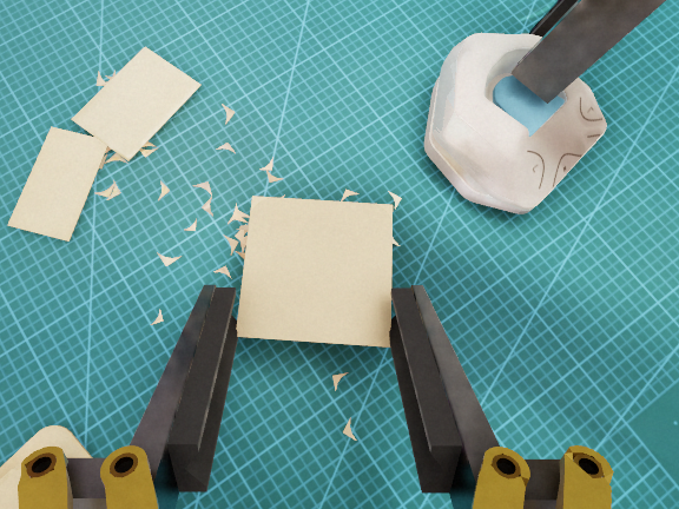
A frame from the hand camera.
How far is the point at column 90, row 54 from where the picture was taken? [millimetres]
237 millimetres
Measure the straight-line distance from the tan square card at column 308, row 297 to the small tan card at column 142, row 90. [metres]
0.146 metres
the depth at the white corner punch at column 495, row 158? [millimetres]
205 millimetres
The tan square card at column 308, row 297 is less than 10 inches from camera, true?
yes
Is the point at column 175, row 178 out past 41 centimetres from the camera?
no
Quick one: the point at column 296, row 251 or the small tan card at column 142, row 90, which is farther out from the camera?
the small tan card at column 142, row 90
